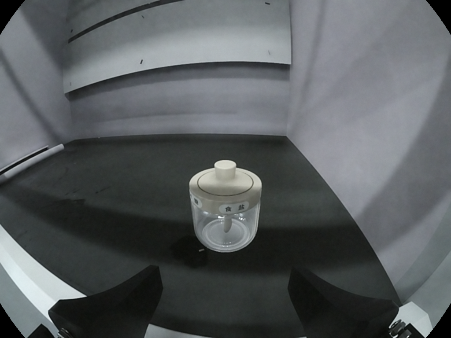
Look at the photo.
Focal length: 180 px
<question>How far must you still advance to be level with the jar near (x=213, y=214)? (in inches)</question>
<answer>2.9in more.</answer>
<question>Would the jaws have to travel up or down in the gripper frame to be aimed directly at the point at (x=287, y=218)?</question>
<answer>Go down.</answer>
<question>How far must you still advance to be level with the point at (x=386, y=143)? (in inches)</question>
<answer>3.0in more.</answer>
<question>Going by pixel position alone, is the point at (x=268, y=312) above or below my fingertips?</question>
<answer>In the photo, the point at (x=268, y=312) is below the fingertips.</answer>
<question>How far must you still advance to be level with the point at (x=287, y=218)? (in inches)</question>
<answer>6.2in more.</answer>
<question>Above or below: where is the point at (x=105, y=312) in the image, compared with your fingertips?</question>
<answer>In the image, the point at (x=105, y=312) is below the fingertips.</answer>
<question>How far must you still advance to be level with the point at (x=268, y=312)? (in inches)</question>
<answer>0.9in more.</answer>
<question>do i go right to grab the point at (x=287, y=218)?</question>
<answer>Yes</answer>
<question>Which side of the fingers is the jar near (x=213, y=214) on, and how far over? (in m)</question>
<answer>That's 0.011m to the left.</answer>
